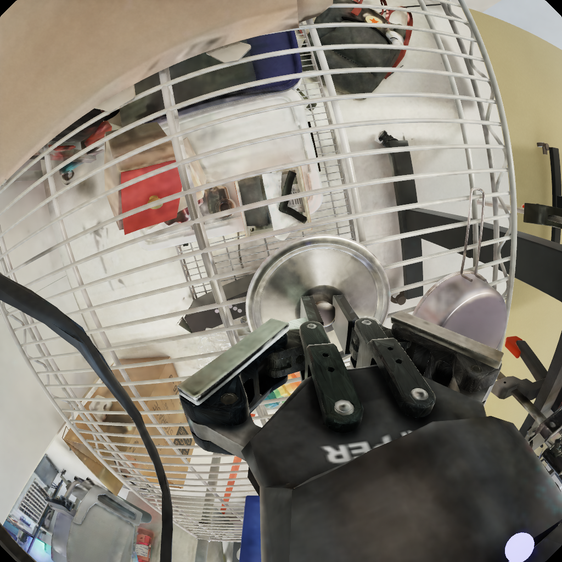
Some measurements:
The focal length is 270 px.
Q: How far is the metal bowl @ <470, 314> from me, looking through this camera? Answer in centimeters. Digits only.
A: 16.0
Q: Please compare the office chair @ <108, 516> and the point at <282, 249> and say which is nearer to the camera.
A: point at <282, 249>
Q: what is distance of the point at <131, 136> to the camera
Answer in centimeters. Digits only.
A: 29.2
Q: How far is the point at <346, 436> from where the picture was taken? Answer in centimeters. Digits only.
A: 6.5
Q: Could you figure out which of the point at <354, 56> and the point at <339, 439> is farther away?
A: point at <354, 56>
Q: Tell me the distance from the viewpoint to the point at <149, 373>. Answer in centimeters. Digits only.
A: 93.4
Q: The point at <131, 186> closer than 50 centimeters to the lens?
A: Yes
